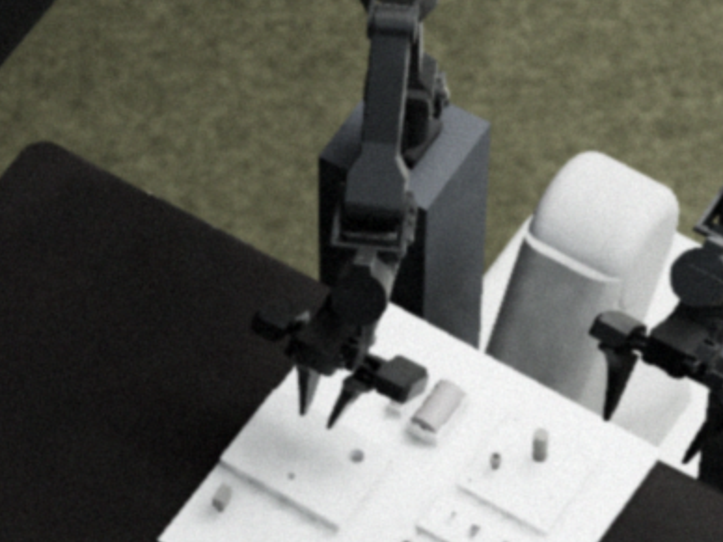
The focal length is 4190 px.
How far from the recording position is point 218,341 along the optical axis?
4506mm

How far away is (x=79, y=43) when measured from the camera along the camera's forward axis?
5.719 meters

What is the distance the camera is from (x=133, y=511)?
4.385 meters

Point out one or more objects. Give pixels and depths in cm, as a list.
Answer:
- large grey cylinder [436, 403]: 441.4 cm

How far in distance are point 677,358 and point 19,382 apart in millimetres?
812

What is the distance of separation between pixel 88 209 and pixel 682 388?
33.64 inches

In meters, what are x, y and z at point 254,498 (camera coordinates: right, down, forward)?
(-0.112, 0.238, 4.385)

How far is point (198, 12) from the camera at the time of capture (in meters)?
5.751

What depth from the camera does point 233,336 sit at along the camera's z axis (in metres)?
4.510

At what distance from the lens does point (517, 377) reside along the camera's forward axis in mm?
4473

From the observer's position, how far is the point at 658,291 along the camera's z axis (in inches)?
205.57

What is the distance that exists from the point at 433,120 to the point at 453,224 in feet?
0.454

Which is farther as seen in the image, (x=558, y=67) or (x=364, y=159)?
(x=558, y=67)

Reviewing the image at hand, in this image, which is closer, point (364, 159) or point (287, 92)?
point (364, 159)

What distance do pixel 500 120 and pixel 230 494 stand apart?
4.571 feet

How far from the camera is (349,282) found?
4.220 meters

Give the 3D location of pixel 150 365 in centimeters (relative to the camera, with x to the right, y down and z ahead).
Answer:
(-22.6, 10.2, 448.8)

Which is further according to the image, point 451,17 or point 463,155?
point 451,17
